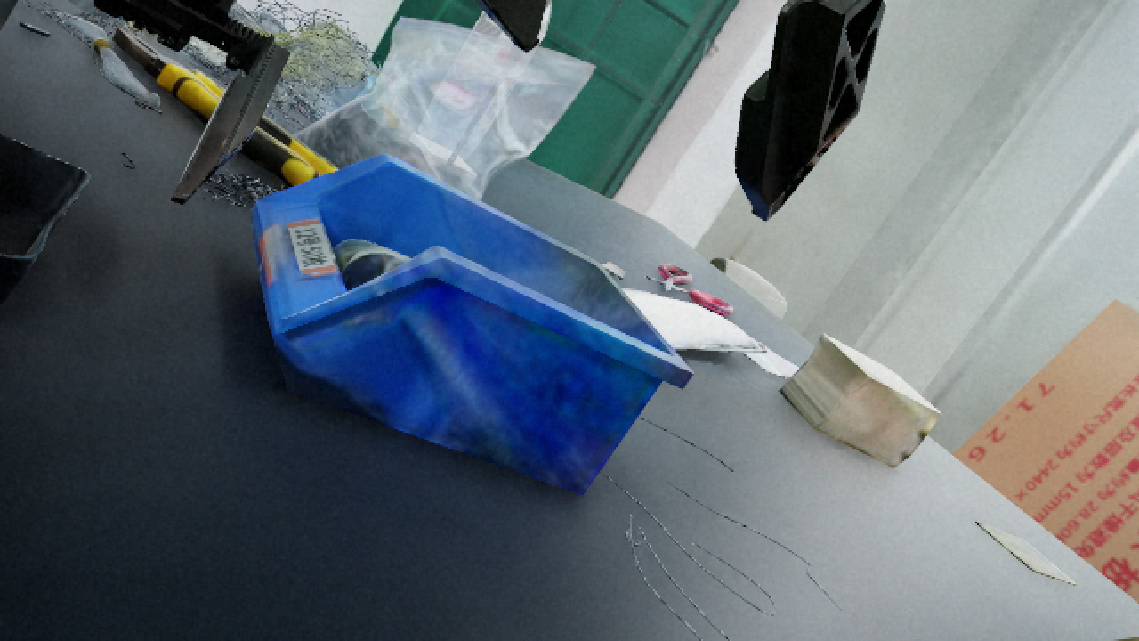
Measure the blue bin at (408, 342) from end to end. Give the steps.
Physical span ≈ 19.6 cm
Edges: (250, 227), (633, 422)
Span in the image = sqrt((633 - 250)^2 + (422 - 227)^2) = 430 px
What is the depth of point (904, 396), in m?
0.92
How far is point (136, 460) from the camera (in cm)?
31.7
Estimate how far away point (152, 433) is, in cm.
33.4
